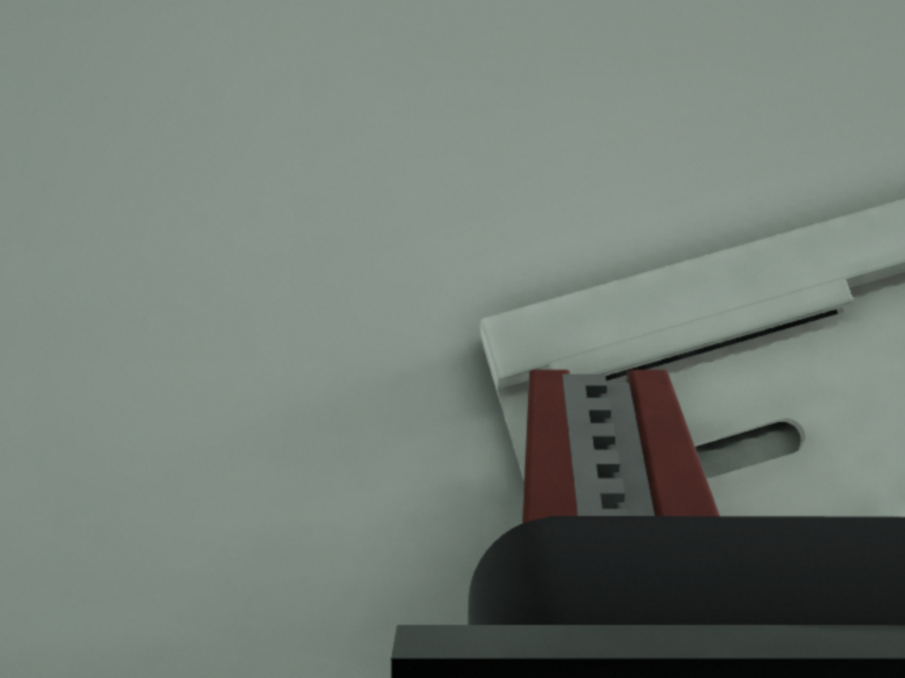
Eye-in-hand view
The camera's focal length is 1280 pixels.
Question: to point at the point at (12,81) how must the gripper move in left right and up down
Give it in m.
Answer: Left by 0.066 m, then up by 0.024 m.

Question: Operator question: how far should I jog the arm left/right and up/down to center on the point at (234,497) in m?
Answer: Left by 0.037 m, then down by 0.011 m.

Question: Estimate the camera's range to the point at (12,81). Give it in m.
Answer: 0.151 m.

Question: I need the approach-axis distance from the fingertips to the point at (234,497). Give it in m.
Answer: 0.007 m.

